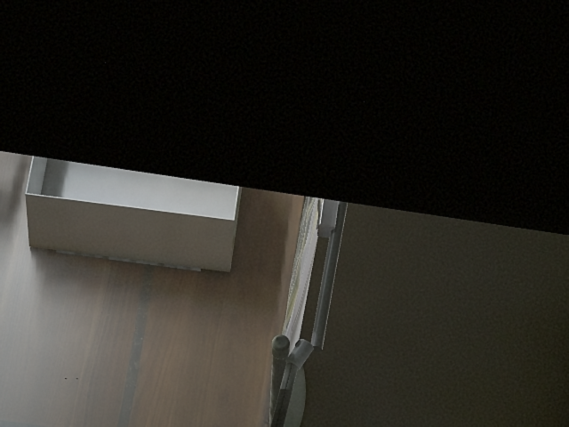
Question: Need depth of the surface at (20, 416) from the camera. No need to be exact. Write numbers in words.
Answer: four hundred ten centimetres

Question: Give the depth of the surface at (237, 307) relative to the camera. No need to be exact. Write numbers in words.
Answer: four hundred twenty-five centimetres

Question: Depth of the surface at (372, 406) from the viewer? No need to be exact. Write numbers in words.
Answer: five hundred twelve centimetres

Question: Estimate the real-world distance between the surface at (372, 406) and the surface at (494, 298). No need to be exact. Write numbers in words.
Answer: forty-one centimetres

